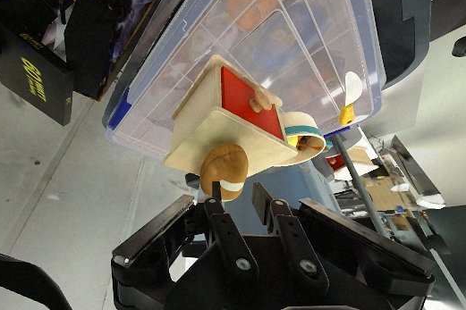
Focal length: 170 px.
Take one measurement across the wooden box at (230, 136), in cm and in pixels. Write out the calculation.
Actual size ≈ 19.0 cm
Edge pixels: (179, 101), (273, 166)
Apparent size = √((273 - 179)² + (166 - 101)²) = 114 px
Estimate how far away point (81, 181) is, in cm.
94.3
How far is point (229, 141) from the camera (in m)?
0.214
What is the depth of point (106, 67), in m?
0.414
